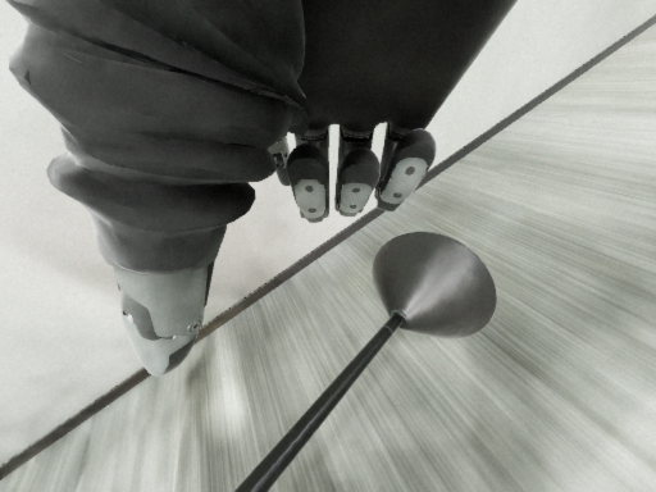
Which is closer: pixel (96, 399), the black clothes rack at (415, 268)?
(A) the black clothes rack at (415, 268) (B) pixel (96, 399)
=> (A)
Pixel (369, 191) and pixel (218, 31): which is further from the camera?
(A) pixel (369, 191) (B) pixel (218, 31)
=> (A)
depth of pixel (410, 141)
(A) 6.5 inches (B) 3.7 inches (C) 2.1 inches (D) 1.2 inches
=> (C)
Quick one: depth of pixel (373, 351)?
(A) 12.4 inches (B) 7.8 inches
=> (A)
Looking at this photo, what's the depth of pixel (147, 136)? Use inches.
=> 0.7 inches.
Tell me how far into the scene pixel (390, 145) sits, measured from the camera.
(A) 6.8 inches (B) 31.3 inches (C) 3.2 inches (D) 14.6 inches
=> (C)
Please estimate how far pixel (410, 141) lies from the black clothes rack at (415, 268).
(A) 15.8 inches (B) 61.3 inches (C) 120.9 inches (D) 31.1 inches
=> (A)
